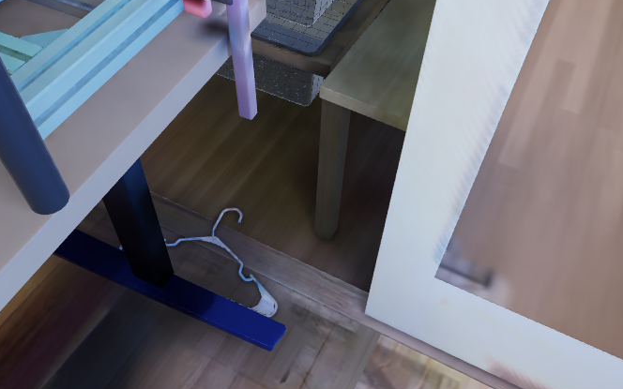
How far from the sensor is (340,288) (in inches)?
52.09

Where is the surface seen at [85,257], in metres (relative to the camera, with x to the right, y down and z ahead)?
(-0.530, 0.148, 1.272)

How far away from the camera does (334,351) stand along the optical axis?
4.046 ft

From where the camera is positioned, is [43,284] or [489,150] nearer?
[489,150]

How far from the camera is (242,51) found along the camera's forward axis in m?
0.562

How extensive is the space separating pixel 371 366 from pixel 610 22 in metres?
0.872

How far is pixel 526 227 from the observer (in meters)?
0.823

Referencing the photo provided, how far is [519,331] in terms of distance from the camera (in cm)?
102.7

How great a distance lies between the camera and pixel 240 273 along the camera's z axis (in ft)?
4.379

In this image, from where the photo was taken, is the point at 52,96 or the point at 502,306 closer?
the point at 52,96

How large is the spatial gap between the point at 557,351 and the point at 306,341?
0.520 m

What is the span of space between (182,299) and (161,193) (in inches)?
15.31

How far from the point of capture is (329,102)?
1051mm

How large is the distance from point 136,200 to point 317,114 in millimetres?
829

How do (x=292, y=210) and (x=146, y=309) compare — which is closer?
(x=146, y=309)

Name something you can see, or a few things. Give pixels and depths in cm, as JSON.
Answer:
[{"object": "white hanger", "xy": [265, 307], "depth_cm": 128.6}]

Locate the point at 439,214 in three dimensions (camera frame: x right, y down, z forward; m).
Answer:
(0.207, 0.032, 0.894)

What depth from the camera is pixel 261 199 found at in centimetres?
149.3
